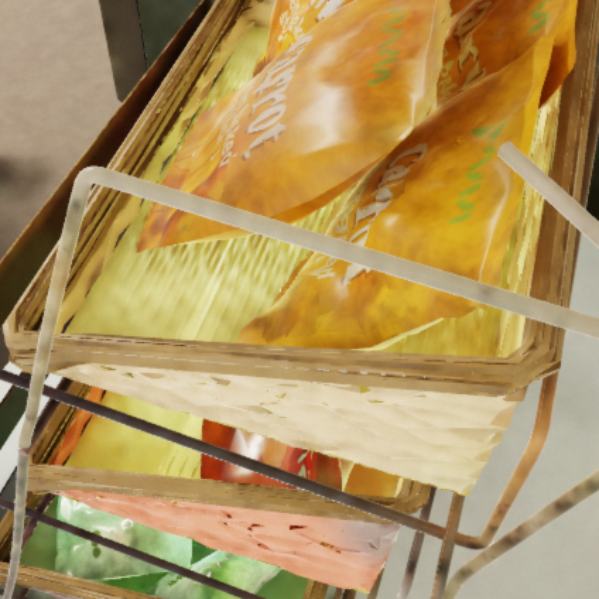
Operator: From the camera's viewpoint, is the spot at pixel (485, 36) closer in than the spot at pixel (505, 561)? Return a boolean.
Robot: True
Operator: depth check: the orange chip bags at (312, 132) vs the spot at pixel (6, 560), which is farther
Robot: spot at pixel (6, 560)
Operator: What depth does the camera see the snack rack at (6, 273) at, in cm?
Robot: 39.4
